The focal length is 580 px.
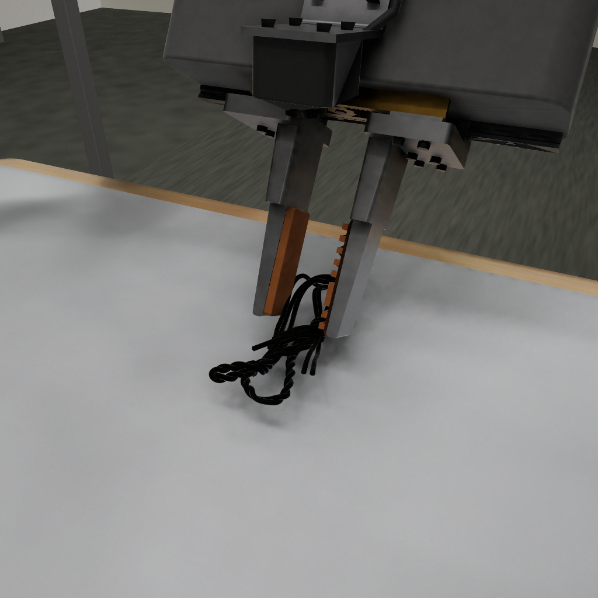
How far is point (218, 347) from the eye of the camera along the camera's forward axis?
220 mm

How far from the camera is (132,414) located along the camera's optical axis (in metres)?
0.192

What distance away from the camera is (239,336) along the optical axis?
0.738ft

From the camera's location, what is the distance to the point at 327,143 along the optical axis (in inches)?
8.63

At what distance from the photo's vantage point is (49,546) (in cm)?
15.4

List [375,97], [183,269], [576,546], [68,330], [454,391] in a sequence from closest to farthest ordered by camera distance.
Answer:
[576,546], [375,97], [454,391], [68,330], [183,269]

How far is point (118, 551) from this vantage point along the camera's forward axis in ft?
0.501

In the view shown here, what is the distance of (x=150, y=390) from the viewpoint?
201 millimetres

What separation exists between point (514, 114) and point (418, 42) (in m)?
0.036

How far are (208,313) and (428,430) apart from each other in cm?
10.1

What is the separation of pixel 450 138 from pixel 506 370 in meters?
0.087

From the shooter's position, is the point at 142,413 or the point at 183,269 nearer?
the point at 142,413

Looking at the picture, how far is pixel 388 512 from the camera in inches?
6.36

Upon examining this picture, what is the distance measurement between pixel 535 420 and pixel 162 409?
122mm

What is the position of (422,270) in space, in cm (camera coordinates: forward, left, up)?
(26.2, -5.6, 1.3)

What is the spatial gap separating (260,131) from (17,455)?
0.134 meters

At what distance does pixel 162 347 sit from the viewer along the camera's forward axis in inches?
8.66

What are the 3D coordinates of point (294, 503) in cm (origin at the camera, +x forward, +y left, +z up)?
(16.4, 0.1, -5.8)

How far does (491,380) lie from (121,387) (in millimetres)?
129

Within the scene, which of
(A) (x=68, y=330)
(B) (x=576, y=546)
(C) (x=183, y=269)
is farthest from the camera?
(C) (x=183, y=269)

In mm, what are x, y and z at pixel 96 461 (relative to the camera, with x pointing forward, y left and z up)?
(177, 62, -49)

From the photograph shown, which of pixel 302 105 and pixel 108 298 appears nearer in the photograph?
pixel 302 105

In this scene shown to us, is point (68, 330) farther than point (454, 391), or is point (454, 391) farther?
point (68, 330)
